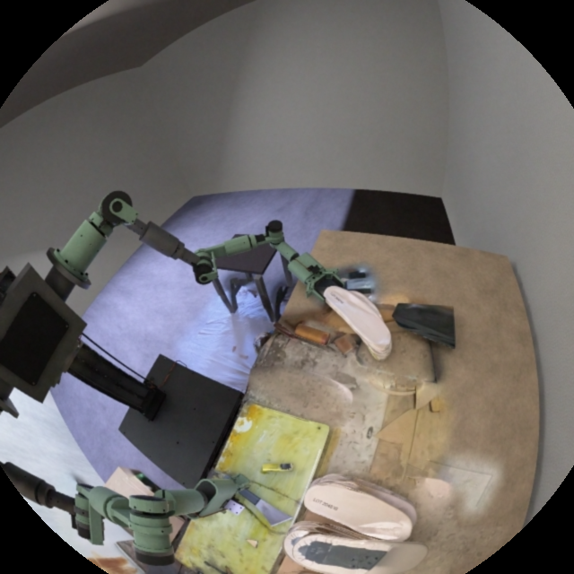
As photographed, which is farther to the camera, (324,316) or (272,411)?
(324,316)

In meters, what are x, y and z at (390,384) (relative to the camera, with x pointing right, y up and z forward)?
(0.292, -0.275, 0.573)

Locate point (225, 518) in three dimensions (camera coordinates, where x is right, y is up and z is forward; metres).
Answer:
(-0.162, -0.610, 0.379)

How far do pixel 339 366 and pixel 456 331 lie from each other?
412 mm

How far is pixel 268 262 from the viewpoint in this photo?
4.612 ft

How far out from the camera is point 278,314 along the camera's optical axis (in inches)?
65.26

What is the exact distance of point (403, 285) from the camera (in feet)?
2.590

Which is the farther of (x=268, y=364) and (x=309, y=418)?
(x=268, y=364)

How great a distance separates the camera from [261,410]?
1.945 feet

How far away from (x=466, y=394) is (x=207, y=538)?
0.832 meters

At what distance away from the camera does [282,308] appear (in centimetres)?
168.7

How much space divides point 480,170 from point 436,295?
3.994 feet

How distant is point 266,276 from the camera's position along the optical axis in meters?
1.956

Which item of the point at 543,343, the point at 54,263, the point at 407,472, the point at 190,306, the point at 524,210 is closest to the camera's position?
the point at 54,263

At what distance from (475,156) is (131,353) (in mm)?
3210

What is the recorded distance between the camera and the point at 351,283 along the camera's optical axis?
85.0 cm

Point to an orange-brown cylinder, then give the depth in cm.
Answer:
[322,338], 68.1 cm

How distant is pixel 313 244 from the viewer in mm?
2114
